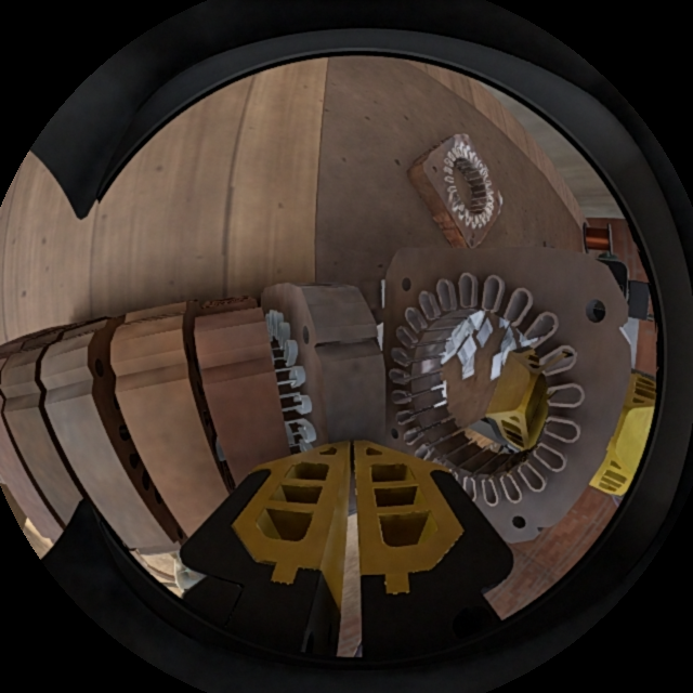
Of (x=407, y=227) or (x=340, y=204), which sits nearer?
(x=340, y=204)

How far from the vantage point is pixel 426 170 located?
198mm

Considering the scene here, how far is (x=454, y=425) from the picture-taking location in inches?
5.16

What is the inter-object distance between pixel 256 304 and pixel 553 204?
0.723 meters

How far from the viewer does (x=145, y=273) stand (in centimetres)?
13.8

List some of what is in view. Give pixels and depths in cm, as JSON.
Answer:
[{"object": "spool", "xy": [604, 234], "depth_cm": 54.4}, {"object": "reddish-brown stator", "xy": [239, 379], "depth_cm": 7.8}]

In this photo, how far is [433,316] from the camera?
110 mm

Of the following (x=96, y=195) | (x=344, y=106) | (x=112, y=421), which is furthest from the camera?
(x=344, y=106)

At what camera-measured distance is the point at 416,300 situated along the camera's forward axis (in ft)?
0.390

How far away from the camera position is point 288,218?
18.0 centimetres

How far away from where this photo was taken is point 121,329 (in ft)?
0.217

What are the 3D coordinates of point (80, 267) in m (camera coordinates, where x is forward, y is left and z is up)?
(0.109, 0.194, 0.057)

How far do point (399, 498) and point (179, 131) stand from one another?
0.843 ft

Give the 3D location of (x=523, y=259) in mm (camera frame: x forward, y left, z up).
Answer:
(69, -59, 29)

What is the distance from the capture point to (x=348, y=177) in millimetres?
191

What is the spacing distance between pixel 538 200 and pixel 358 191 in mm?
462

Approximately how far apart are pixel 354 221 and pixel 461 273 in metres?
0.141
